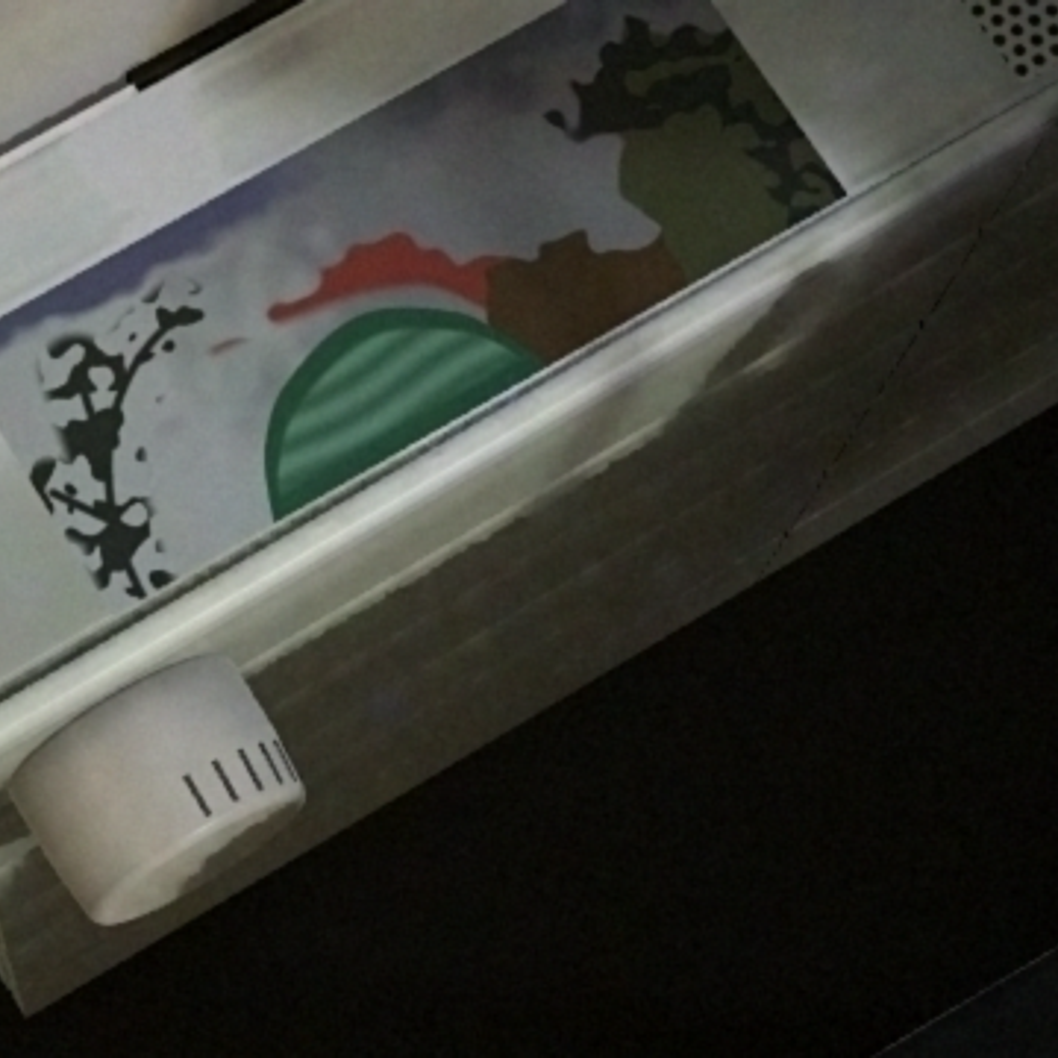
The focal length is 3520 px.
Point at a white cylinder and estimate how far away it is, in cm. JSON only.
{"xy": [151, 792], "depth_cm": 81.3}
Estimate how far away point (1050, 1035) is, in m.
0.662
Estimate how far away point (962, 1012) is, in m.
0.664
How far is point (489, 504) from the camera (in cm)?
86.8
